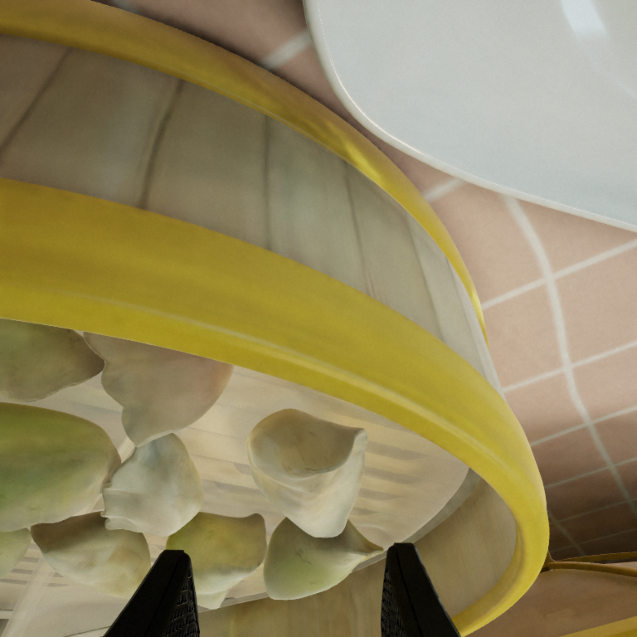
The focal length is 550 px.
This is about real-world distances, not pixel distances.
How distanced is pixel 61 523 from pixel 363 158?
140 mm

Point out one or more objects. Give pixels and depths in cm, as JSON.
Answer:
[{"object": "dumpling", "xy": [303, 488], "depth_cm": 12.8}]

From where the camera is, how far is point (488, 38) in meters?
0.095

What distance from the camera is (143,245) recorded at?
6.3 centimetres

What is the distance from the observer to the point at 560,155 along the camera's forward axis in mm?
110

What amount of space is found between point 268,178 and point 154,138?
18 mm

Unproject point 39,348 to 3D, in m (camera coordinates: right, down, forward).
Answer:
(-0.050, 0.005, 0.099)

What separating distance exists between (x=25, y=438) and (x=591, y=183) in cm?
13.4

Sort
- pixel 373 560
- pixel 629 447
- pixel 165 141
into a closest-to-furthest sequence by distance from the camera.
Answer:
pixel 165 141 → pixel 373 560 → pixel 629 447

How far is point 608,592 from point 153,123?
261 mm

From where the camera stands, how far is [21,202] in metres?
0.060

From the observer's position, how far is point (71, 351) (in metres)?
0.103

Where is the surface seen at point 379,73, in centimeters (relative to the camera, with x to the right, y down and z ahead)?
(1.0, -3.9, 8.7)

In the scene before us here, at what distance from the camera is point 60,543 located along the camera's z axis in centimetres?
15.5

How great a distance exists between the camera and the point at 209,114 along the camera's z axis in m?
0.091

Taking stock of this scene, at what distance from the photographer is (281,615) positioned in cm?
24.3

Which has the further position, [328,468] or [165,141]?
[328,468]

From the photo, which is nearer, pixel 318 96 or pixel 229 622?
pixel 318 96
